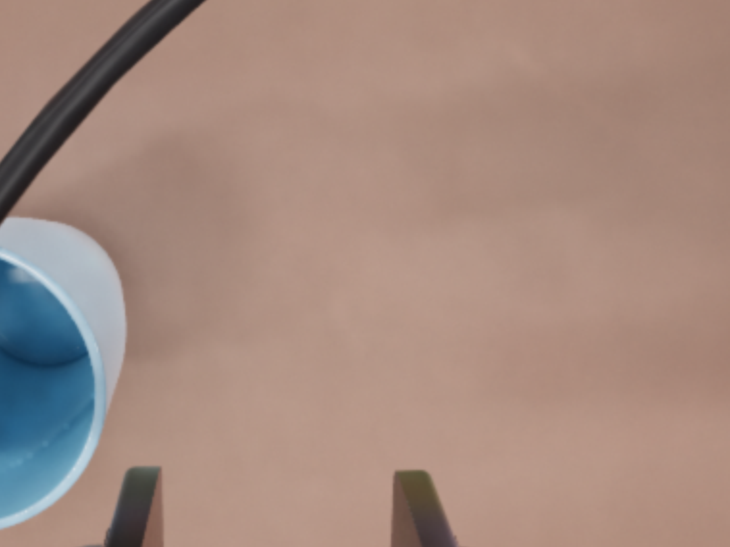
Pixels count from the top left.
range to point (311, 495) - 0.37 metres
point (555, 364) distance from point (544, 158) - 0.07 metres
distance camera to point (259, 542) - 0.37 metres
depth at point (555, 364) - 0.37 metres
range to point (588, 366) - 0.37 metres
